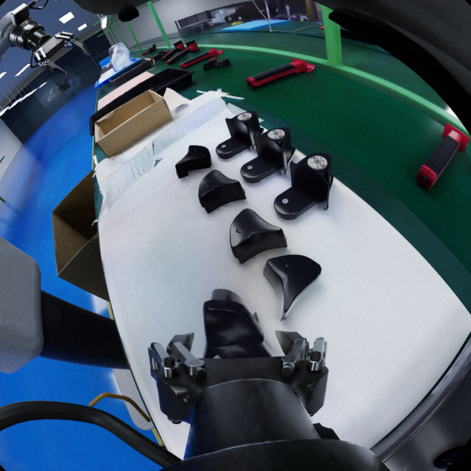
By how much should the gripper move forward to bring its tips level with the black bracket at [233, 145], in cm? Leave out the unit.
15
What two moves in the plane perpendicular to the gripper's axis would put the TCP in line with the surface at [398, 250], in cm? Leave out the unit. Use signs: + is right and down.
(21, -8)
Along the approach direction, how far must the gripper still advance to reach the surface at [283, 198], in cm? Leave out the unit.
7
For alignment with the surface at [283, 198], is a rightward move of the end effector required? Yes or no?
Yes.
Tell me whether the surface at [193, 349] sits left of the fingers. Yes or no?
Yes.
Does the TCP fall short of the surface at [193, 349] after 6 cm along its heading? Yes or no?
No.
